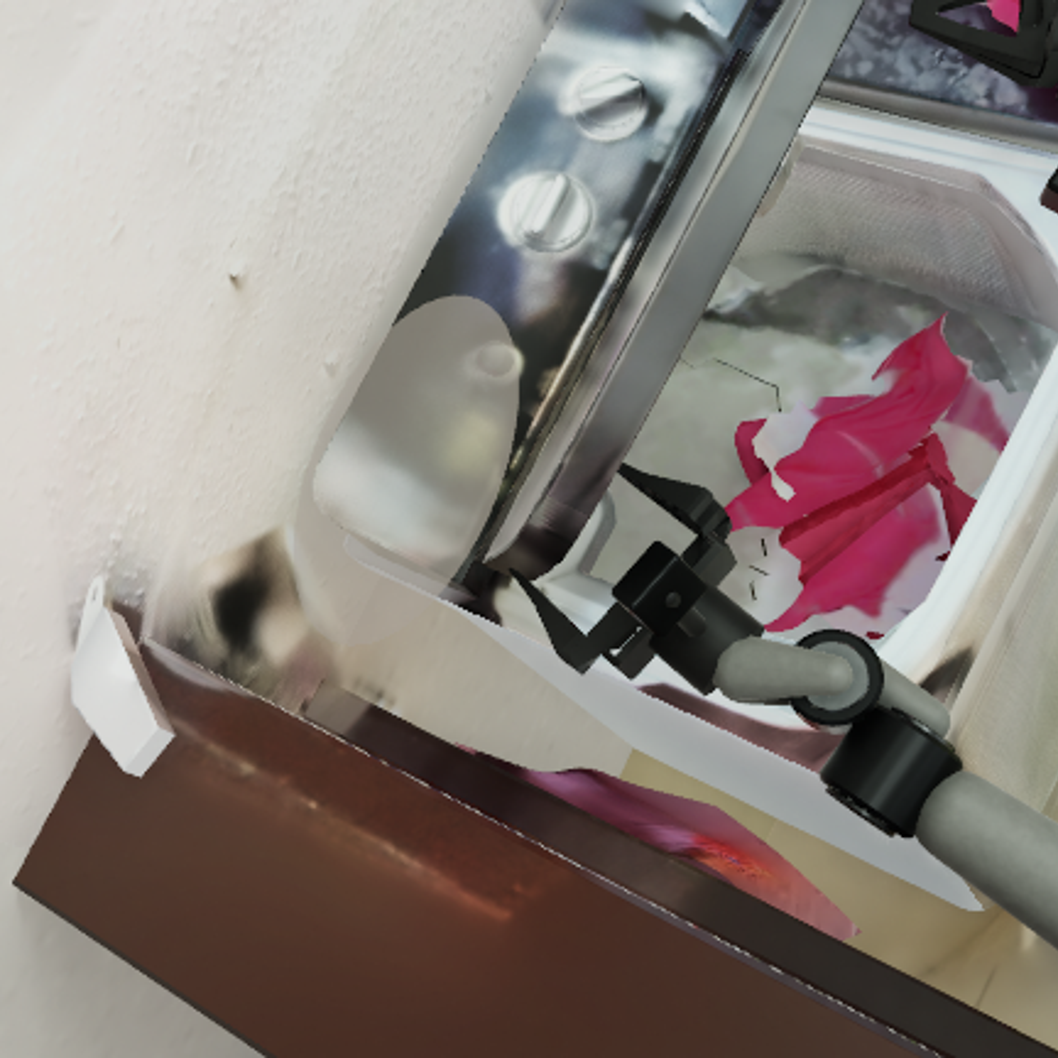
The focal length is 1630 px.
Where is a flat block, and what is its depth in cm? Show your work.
Position in the image: (121, 689)
Edges: (87, 634), (146, 771)
Size in pixels = √((146 - 87)² + (771 - 634)²) = 149 px
Real size ≈ 10.0 cm
Distance from the camera = focal length · real size / size in pixels = 1630 · 10.0 / 149 = 109.4 cm
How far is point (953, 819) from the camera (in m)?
0.92
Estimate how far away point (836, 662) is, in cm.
94.7
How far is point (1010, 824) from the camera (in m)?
0.92
